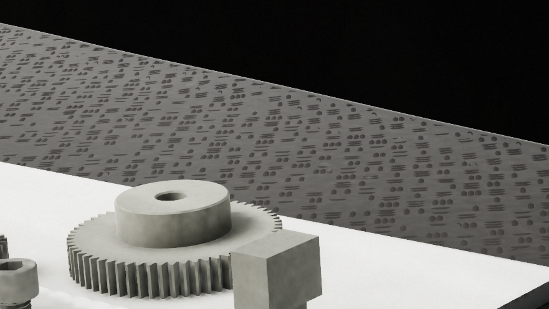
Of the small gray cylinder @ x=15, y=285 and the point at x=1, y=185, the shallower in depth is the small gray cylinder @ x=15, y=285.
The straight-line distance between the large gray gear @ x=177, y=221 and the gray rectangular block @ x=278, y=260 is 0.067m.
From the viewpoint of this photo, the large gray gear @ x=177, y=221 is 0.551m away.
Measured from the camera, the gray rectangular block @ x=278, y=260 is 0.490m away.
